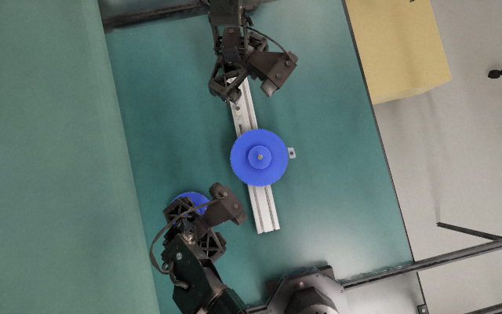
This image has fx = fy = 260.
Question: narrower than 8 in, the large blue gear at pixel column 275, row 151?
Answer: yes

